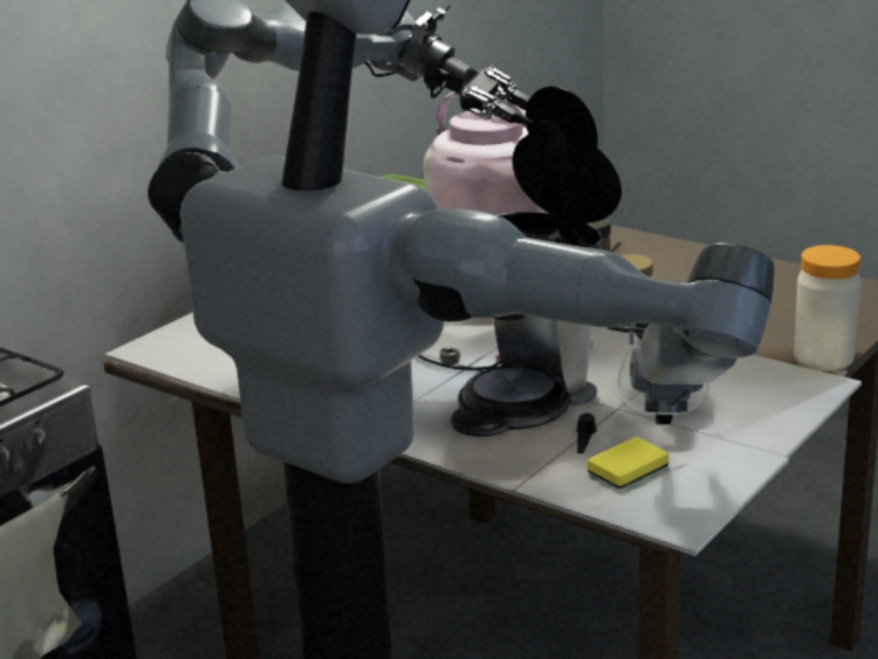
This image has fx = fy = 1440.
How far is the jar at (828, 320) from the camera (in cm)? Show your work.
Real span ≈ 10.5 cm
Edge pixels: (795, 318), (857, 323)
Span in pixels = √((857 - 795)² + (323 - 318)²) = 62 px
Distance from the camera = focal length × real span / span in pixels = 1440 × 10.5 / 62 = 243.9 cm
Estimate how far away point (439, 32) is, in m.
3.874
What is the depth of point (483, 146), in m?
2.667
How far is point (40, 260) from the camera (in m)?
2.936
